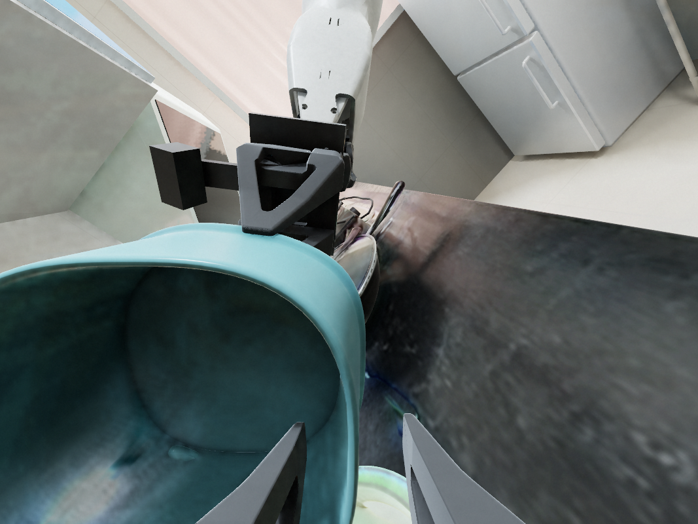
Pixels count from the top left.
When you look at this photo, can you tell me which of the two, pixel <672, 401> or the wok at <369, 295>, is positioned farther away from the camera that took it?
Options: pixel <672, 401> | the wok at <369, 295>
the wok at <369, 295>
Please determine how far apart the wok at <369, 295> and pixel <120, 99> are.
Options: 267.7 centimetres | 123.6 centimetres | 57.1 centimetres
57.1 centimetres
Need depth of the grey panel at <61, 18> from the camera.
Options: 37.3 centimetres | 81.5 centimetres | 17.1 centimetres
37.3 centimetres
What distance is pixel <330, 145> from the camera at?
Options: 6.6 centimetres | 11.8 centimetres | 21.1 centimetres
21.1 centimetres
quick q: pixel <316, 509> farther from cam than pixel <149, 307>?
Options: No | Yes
No
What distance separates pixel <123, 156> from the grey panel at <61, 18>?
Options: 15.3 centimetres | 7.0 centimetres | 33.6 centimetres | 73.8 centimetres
33.6 centimetres
